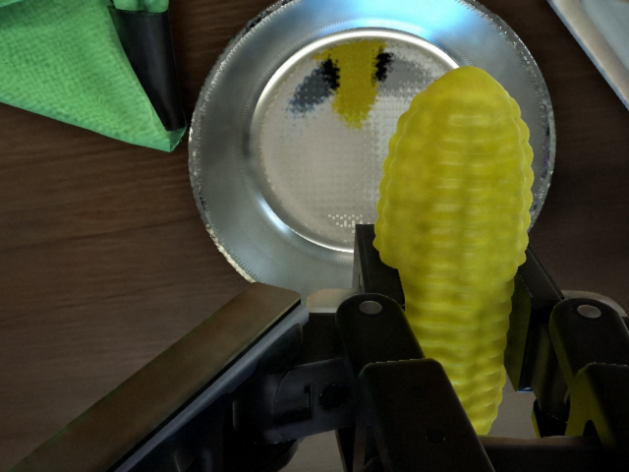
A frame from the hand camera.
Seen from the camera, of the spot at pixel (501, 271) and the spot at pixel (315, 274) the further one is the spot at pixel (315, 274).
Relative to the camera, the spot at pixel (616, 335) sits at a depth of 11.8 cm.
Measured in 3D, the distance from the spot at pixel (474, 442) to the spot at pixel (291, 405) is 4.1 cm.
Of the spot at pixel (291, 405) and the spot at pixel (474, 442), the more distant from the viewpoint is the spot at pixel (291, 405).
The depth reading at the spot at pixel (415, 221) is 13.8 cm.
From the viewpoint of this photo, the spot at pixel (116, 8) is 24.3 cm away.
